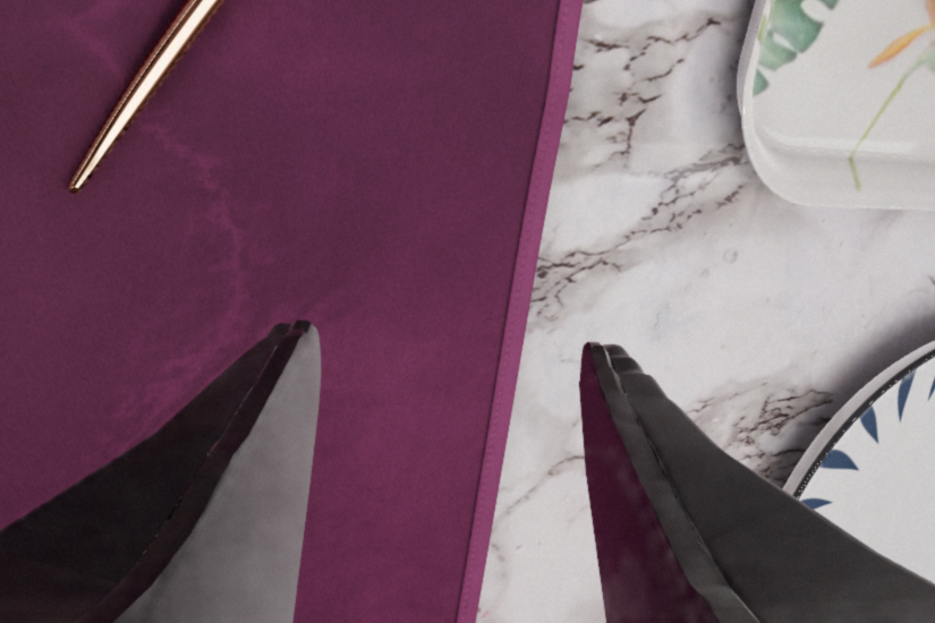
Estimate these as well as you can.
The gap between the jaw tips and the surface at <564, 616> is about 31.3 centimetres.
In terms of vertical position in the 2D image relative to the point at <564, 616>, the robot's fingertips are further up.
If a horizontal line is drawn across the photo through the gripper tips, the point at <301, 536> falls below it.
